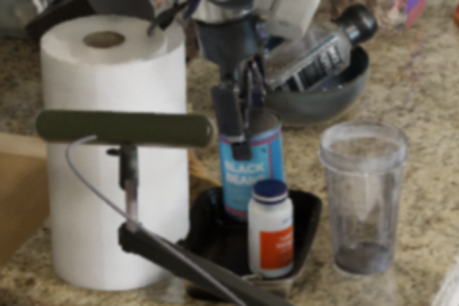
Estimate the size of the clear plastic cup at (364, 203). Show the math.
Physical size ≈ 17.6 cm
Edge pixels: (364, 120), (364, 274)
Apparent size = 274 − 120 = 154 px
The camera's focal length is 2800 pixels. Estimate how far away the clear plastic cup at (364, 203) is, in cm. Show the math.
Distance from the camera = focal length × physical size ÷ apparent size = 2800 × 17.6 ÷ 154 = 320.0 cm
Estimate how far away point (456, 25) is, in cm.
384.7
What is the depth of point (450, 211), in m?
3.352
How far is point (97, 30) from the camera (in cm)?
313.9
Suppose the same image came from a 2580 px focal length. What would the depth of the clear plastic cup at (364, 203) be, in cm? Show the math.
Distance from the camera = focal length × physical size ÷ apparent size = 2580 × 17.6 ÷ 154 = 294.9 cm
